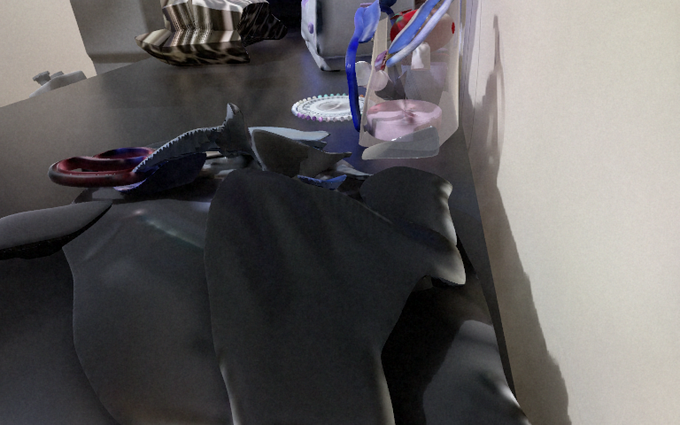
When the white round pin wheel at (331,109) and the clear pouch at (414,79) are compared by distance to the camera, the closer is the clear pouch.
A straight line from the white round pin wheel at (331,109) to the surface at (150,270) would be 25 cm long.
Seen from the camera, of the surface at (289,340) and the surface at (150,270) the further one is the surface at (150,270).
The surface at (236,284) lies at roughly 13 cm from the camera.
